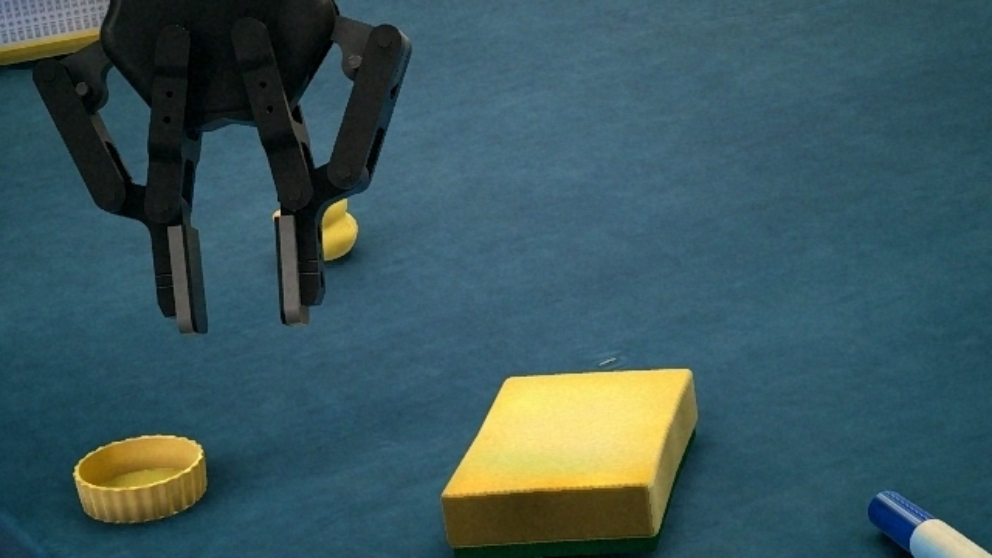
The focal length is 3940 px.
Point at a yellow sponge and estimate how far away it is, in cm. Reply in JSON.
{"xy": [591, 482], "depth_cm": 129.6}
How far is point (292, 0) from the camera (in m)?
1.377
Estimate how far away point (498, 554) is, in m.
1.310
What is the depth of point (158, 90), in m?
1.375
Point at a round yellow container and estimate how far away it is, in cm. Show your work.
Position in the image: (115, 481)
Edge pixels: (77, 491), (205, 467)
Apparent size = √((205 - 77)² + (491 - 467)²) = 130 px
Actual size ≈ 4.6 cm
Depth = focal length × actual size / apparent size = 3940 × 4.6 / 130 = 139.4 cm
